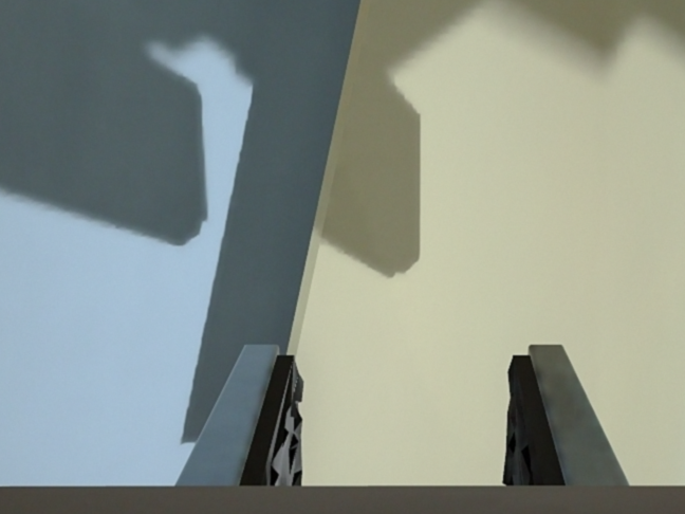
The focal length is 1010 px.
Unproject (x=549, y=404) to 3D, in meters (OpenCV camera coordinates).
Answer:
(0.021, 0.015, 0.103)

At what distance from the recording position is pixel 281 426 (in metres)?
0.104

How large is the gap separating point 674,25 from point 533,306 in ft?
0.252

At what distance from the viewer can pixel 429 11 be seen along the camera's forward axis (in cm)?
15.2

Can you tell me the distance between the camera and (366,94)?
0.145m

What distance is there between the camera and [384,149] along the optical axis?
15.1 centimetres

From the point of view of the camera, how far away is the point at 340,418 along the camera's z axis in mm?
156

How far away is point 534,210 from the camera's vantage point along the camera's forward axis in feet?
0.624

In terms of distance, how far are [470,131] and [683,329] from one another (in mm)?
129

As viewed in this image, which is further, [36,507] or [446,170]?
[446,170]

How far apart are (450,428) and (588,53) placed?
0.253ft

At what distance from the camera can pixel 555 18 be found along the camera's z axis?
7.16 inches

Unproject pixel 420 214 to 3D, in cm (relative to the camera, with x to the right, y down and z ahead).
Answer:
(1.2, -0.7, 16.1)

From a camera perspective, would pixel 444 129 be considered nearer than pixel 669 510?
No

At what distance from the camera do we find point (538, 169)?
0.618ft

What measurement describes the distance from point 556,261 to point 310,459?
0.247ft

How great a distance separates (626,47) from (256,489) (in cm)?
19.9

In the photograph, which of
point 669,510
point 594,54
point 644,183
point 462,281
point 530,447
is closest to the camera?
point 669,510

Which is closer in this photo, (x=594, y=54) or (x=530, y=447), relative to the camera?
(x=530, y=447)

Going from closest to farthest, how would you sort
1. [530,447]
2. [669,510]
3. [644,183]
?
[669,510] < [530,447] < [644,183]

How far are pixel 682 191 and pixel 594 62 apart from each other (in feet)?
0.213

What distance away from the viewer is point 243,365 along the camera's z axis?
114 mm

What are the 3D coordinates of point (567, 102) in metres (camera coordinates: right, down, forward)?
(0.043, -0.030, 0.192)
